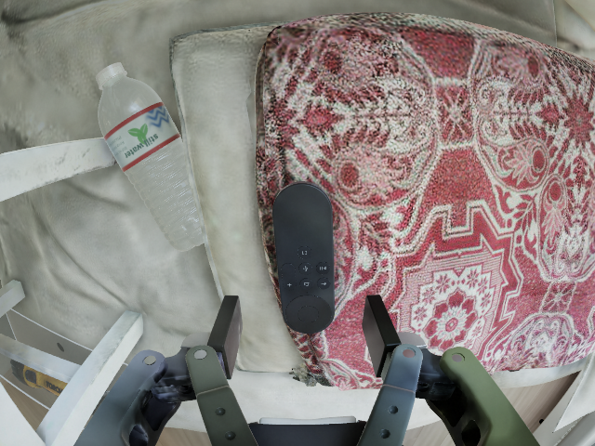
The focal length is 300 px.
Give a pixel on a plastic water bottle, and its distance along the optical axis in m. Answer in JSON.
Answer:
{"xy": [151, 140], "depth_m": 0.230}

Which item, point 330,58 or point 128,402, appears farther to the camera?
point 330,58

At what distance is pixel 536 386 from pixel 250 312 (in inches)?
68.95

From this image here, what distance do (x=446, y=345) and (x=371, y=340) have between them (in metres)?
0.155

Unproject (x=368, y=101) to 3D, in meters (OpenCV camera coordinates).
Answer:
(0.045, -0.076, 0.175)

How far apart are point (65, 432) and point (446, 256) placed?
0.365 meters

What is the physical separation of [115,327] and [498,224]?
1.387ft

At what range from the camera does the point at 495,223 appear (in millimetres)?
198

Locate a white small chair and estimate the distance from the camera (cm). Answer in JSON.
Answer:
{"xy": [50, 433], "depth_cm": 15.6}

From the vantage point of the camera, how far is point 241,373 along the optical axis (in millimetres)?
347

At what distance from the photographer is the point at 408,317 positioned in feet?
0.724

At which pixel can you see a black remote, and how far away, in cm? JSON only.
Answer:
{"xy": [308, 208], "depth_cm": 18.7}

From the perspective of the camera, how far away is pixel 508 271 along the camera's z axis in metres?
0.212

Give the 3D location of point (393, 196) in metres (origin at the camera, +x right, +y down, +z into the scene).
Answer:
(0.064, -0.018, 0.192)

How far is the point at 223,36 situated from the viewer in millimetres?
208

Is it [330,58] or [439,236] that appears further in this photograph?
[439,236]

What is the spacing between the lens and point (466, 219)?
7.78 inches

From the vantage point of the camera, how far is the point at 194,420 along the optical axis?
1.191ft

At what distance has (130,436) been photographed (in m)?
0.078

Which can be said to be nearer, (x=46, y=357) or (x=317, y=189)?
(x=317, y=189)
